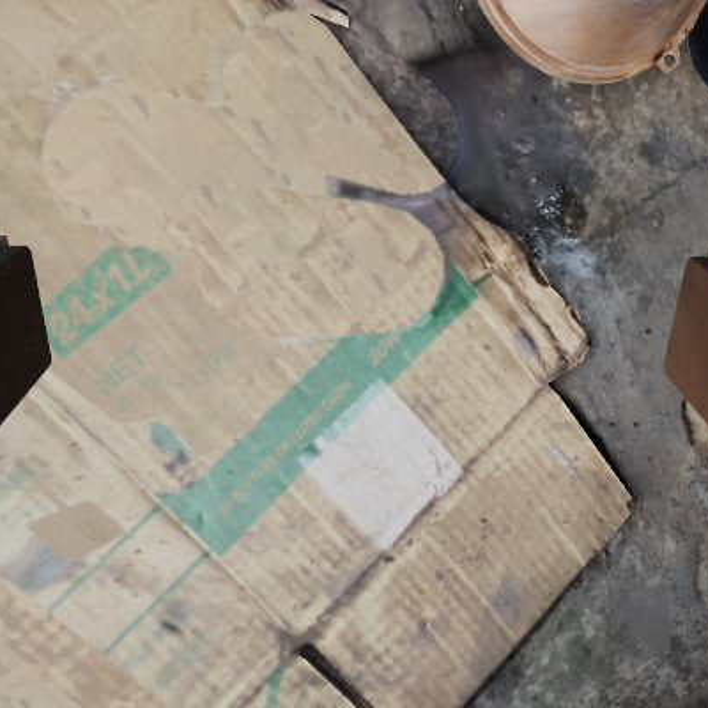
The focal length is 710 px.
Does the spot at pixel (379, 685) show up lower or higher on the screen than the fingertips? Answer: lower
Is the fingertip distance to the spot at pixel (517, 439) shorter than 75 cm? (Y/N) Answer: Y
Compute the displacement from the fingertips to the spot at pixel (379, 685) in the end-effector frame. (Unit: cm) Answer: 1.1 right; 28.5 down; 17.8 forward
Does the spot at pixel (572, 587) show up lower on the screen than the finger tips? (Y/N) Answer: Y
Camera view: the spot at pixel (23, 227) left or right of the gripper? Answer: left
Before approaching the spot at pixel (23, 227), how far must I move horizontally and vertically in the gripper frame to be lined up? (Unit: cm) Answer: 14.3 left; 5.4 down
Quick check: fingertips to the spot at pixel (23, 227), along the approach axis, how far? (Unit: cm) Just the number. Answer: 22.5
